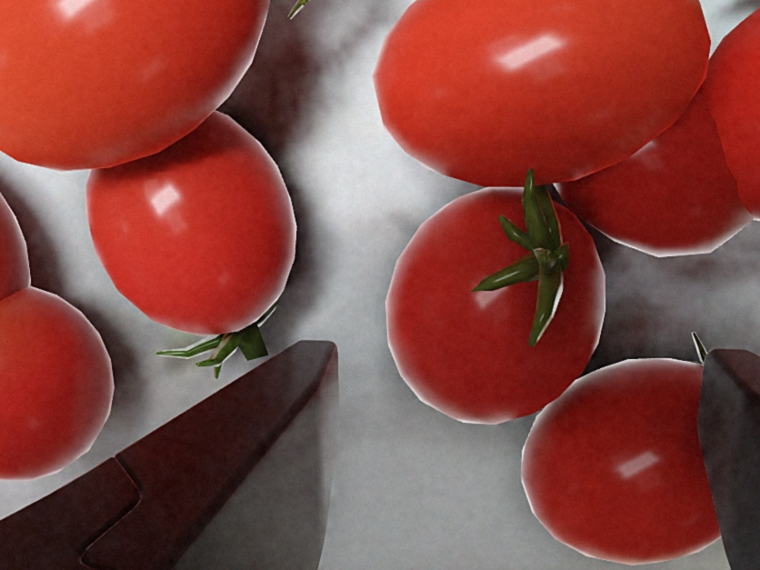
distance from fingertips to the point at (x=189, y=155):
2 in.
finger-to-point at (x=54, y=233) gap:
3 in.
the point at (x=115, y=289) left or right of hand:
Left.
